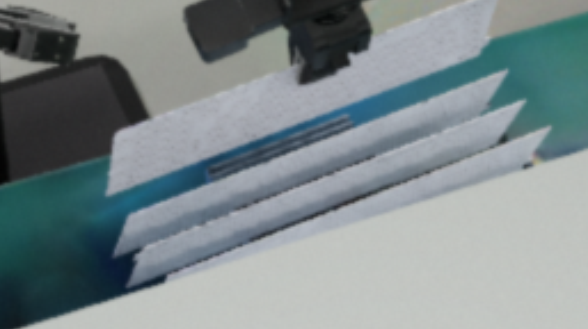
Of the surface at (250, 318) and the white circuit board at (435, 49), which sits deeper in the scene?
=> My answer is the white circuit board at (435, 49).
The surface at (225, 259) — depth?
=> It's 3.06 meters away.
Which one is closer to the lens, the surface at (175, 298) or the surface at (8, 188), in this image?
=> The surface at (175, 298) is closest.
Tell me if the surface at (582, 170) is nearer to the camera than 3 meters. True or false?
=> True
So how far away from us is the surface at (21, 277) in this picture?
=> 3.20 meters or so.
Measure the surface at (175, 298) to the white circuit board at (435, 49), straight line.
=> Around 1.89 meters.
Tell me the distance from the camera to the surface at (266, 124).
=> 3.15 meters or so.
